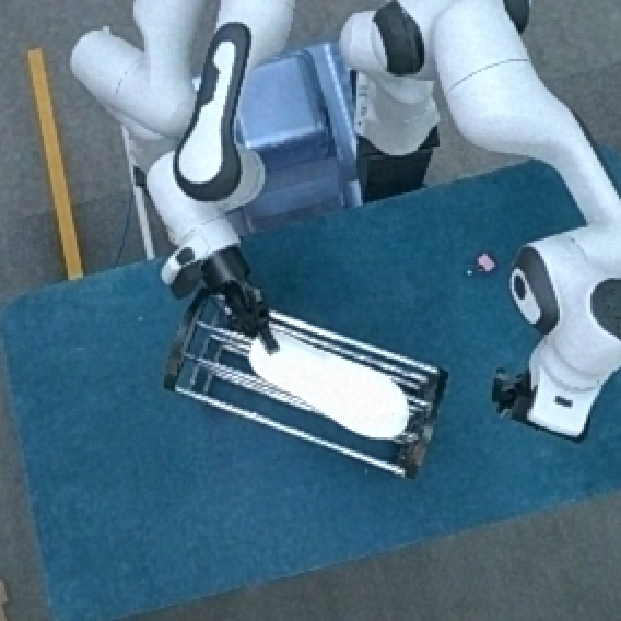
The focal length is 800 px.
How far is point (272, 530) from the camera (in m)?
1.604
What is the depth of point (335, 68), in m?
2.173
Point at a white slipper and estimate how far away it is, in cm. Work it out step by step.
Pixel: (355, 392)
Opposite edges: (253, 345), (406, 421)
Size in pixels = √((406 - 253)² + (421 - 345)²) = 171 px
True size ≈ 27.4 cm
Depth = focal length × true size / size in pixels = 800 × 27.4 / 171 = 128.2 cm
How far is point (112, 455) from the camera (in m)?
1.648
